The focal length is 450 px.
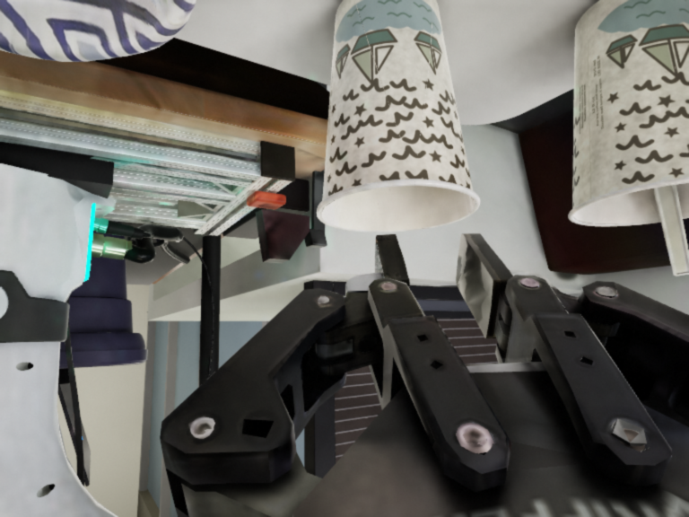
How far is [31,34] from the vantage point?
0.716 ft

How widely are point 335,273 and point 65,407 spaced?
51.8 centimetres

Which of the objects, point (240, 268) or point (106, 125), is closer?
point (106, 125)

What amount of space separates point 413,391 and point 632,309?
0.217 feet

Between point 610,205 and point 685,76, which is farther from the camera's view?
point 610,205

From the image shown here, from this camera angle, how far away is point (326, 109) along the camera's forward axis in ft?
1.671

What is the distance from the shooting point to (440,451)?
0.241 feet

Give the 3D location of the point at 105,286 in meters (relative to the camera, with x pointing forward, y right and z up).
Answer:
(0.663, -0.349, -0.041)

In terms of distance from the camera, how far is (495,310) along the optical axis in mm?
139

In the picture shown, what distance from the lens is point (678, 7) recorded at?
228mm

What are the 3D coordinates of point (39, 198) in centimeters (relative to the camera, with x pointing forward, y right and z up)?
(37.9, -25.5, 5.0)

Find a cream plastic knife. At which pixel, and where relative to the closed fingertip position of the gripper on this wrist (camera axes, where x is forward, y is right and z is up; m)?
(669, 224), offset (0.100, 0.165, 0.020)

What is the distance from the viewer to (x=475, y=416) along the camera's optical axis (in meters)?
0.077

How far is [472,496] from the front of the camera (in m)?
0.071

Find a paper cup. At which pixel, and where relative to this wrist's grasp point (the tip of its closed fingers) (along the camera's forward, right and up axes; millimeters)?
(424, 166), offset (29, 5, 41)

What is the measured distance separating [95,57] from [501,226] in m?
0.814

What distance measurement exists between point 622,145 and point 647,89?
0.096 ft

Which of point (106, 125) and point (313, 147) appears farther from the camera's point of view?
point (313, 147)

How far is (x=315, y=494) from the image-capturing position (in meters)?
0.074
